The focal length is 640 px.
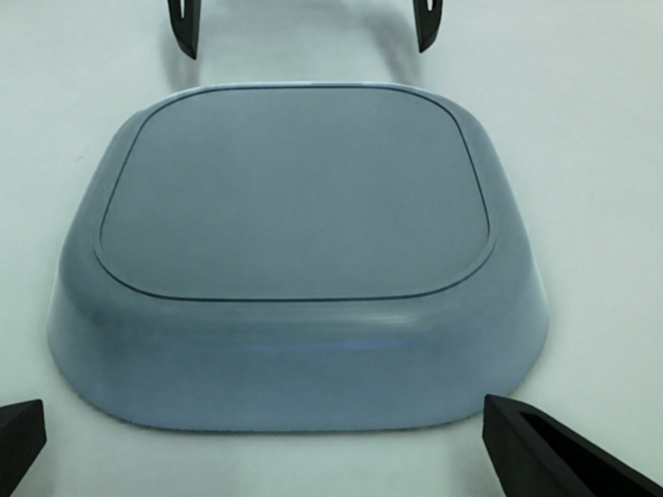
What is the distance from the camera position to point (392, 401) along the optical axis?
0.14 meters

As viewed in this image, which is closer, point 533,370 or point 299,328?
point 299,328

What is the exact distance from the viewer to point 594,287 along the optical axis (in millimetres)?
174

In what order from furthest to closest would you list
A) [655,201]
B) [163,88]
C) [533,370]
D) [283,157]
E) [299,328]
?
1. [163,88]
2. [655,201]
3. [283,157]
4. [533,370]
5. [299,328]

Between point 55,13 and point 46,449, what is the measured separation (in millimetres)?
262

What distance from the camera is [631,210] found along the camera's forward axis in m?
0.20

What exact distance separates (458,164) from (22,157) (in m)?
0.15

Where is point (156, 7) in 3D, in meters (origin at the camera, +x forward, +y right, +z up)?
(0.330, -0.091, 0.126)

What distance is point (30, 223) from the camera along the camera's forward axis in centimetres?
19.5

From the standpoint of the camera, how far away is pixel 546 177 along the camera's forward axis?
0.21 meters

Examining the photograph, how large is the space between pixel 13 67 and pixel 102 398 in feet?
0.65

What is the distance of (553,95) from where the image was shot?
0.26m

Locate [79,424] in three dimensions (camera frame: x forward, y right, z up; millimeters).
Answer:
(141, -56, -39)

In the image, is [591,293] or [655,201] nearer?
[591,293]

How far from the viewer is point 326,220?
15.7cm

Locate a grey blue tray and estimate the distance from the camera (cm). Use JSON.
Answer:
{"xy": [281, 313], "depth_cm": 13.4}

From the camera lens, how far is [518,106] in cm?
25.0

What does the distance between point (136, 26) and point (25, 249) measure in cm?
16.7
